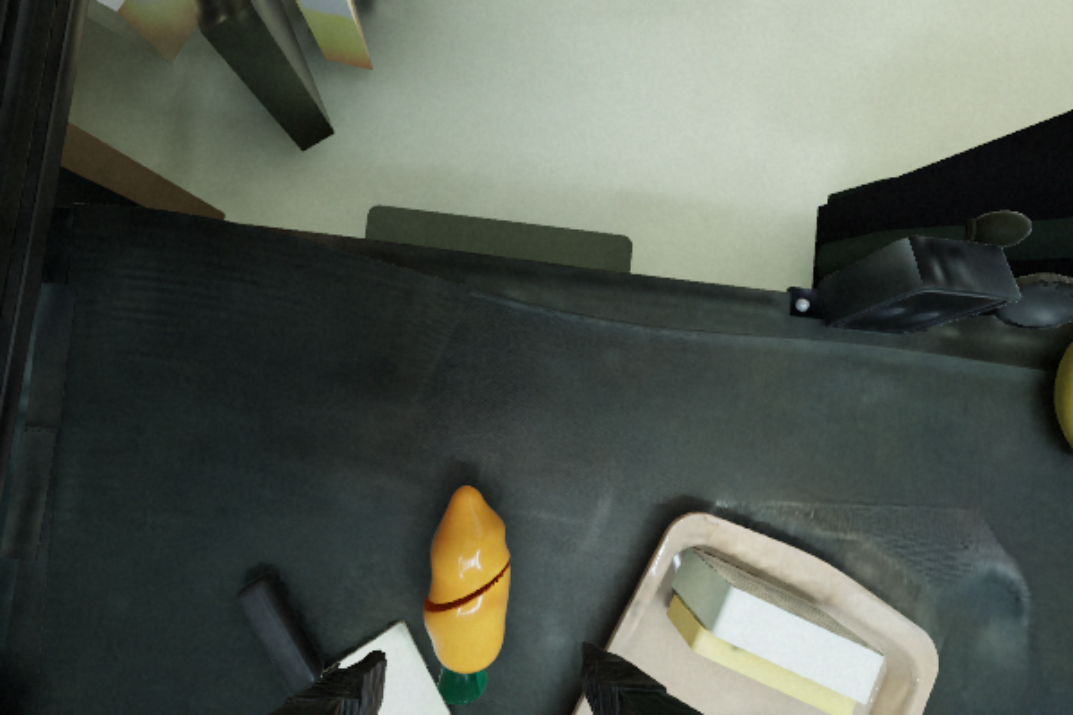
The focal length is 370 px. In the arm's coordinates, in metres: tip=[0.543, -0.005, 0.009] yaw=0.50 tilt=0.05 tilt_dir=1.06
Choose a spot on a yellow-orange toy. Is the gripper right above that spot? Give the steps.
Yellow-orange toy: at (461, 574)
Spot straight below the gripper: (484, 595)
Offset right in the picture ~ -0.010 m
Offset up in the picture ~ 0.008 m
Picture right, in the arm's axes = (cos(yaw), sin(yaw)) = (cos(0.50), sin(0.50)) = (0.878, 0.479)
Picture up, in the arm's axes = (-sin(yaw), cos(yaw)) = (-0.479, 0.878)
Move = offset right * picture right + offset up * picture up = -0.010 * (0.878, 0.479) + 0.008 * (-0.479, 0.878) = (-0.013, 0.002) m
Goal = tip + move = (0.543, -0.005) + (-0.013, 0.002) = (0.530, -0.003) m
Distance to move = sqrt((-0.013)**2 + 0.002**2) = 0.013 m
Lined up (within 0.02 m)? 0.013 < 0.02, so yes
